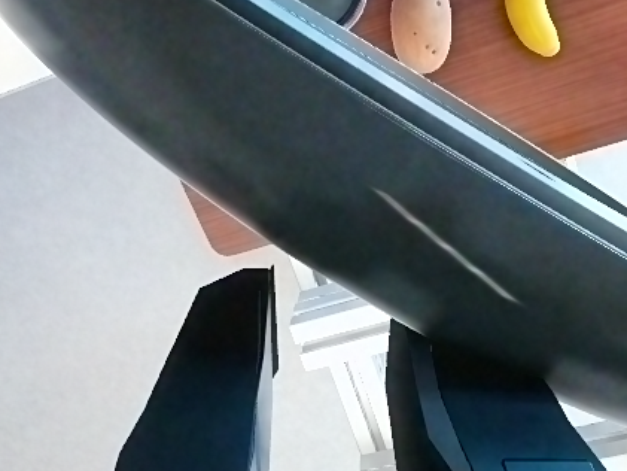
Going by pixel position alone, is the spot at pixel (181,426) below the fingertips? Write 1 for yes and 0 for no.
1

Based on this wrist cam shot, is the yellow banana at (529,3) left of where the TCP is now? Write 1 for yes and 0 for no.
0

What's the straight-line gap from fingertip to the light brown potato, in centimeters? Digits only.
28.2

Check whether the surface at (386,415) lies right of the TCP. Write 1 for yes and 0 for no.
1

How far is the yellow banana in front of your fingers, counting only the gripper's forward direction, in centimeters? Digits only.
27.9

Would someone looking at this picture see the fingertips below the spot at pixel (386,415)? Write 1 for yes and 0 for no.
0

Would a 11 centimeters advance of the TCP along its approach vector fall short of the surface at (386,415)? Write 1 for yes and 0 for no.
1

